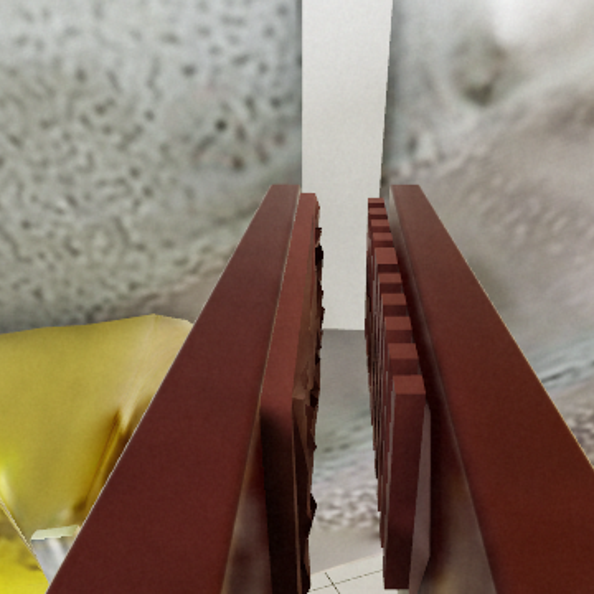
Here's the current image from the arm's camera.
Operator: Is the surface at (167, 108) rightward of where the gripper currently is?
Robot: no
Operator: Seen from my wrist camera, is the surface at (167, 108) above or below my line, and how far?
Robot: up 1.3 cm
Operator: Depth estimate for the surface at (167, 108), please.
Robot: about 11.4 cm
